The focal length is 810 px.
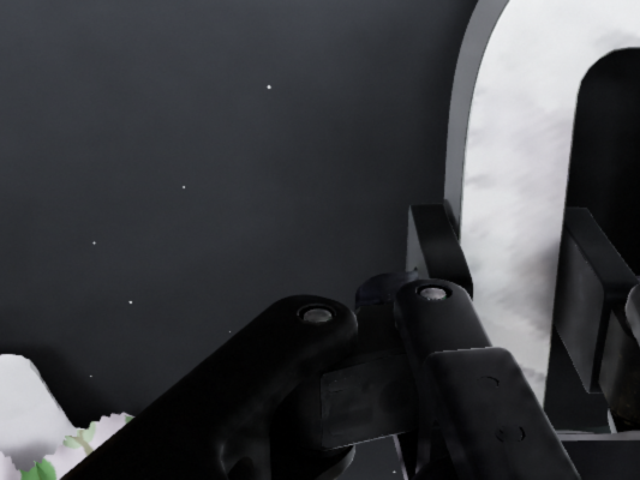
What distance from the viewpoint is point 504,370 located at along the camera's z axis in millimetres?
98

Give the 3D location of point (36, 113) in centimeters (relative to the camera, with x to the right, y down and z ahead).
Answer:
(-6.8, -3.0, 19.6)

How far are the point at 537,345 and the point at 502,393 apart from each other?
74 mm

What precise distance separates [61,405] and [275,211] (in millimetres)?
86

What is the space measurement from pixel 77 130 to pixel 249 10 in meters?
0.052

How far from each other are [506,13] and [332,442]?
7.7cm

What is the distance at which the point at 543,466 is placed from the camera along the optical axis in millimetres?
82

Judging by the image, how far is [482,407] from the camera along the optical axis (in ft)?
0.301

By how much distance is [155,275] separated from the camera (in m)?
0.211

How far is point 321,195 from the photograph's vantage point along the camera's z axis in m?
0.198

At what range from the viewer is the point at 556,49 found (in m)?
0.140

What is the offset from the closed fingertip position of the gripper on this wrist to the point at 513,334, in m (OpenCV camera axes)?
(0.002, 0.018, -0.008)

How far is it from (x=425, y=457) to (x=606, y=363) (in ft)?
0.152

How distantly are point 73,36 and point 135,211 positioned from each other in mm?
44

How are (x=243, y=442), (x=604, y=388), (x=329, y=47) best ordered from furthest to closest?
(x=329, y=47)
(x=604, y=388)
(x=243, y=442)

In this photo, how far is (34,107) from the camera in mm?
196

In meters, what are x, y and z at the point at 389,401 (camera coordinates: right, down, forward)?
(0.011, 0.025, 0.123)

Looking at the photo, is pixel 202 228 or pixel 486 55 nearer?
pixel 486 55

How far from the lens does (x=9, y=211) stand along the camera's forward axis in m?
0.207

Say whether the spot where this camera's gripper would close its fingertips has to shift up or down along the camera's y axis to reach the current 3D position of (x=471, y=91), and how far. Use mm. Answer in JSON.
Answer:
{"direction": "up", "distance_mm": 28}

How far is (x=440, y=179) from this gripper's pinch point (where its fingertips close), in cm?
3.0

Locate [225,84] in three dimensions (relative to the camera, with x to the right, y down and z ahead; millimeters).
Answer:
(-22, -36, 190)

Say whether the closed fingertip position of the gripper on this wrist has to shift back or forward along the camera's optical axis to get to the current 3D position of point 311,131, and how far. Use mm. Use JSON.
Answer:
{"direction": "forward", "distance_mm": 22}

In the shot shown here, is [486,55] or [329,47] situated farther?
[329,47]

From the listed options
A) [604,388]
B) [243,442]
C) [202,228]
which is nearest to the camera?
[243,442]

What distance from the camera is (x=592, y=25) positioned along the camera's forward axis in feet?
0.454

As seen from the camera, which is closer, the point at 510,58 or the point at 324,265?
the point at 510,58
